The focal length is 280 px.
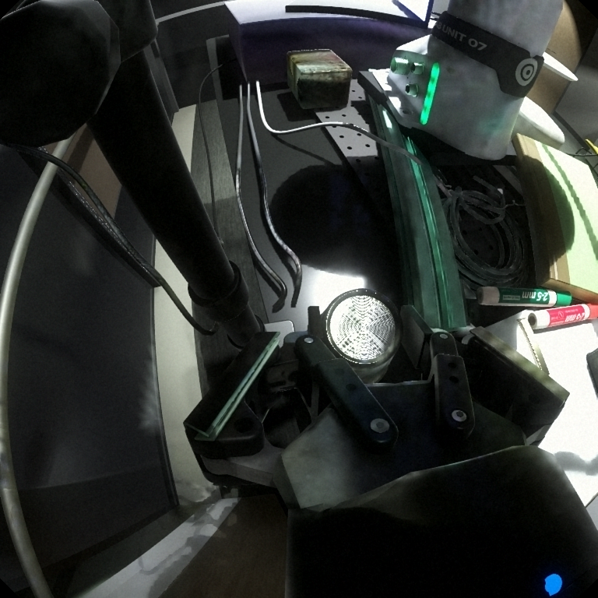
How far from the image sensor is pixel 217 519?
717 millimetres

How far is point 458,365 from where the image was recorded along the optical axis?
93 millimetres

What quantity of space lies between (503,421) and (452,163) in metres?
0.289

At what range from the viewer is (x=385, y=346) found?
152 mm

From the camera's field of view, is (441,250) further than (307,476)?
Yes

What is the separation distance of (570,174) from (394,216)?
274 mm

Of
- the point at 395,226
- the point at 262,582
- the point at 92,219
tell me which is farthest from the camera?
the point at 92,219

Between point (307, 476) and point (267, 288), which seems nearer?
point (307, 476)

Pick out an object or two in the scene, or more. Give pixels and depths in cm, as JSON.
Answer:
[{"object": "cable coil", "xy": [519, 267], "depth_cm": 23.3}, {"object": "green marker", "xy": [508, 294], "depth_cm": 20.4}, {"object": "red marker", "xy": [542, 322], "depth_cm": 18.5}, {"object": "small box", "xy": [319, 89], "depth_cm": 31.5}]

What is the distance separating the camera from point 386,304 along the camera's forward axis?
0.160 meters

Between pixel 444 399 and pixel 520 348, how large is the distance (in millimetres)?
184

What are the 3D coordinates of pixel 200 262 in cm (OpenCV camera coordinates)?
(-3.9, -1.4, 10.6)

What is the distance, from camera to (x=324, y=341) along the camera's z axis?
0.509 ft

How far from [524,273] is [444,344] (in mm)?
231

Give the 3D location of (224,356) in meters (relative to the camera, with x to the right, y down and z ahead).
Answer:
(-0.334, 0.257, 1.219)

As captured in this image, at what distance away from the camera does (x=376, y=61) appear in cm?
36.5

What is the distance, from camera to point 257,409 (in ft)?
0.338

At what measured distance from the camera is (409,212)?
226mm
